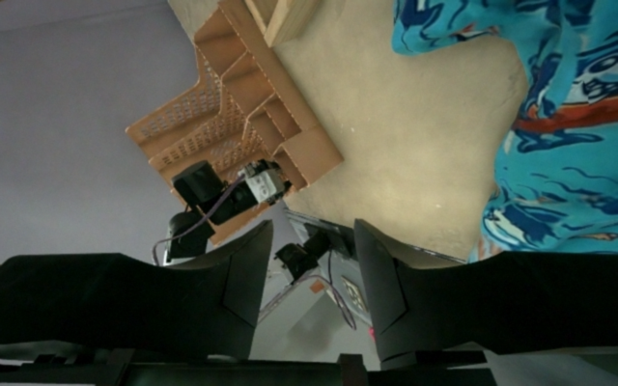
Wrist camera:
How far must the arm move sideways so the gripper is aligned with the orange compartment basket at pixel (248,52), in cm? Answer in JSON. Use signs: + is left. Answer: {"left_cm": 10.9}
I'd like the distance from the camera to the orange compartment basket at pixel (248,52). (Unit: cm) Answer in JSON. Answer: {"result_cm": 35.9}
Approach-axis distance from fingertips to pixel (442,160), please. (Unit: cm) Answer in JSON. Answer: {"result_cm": 11.5}
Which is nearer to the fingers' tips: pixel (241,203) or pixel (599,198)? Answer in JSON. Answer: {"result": "pixel (599,198)"}
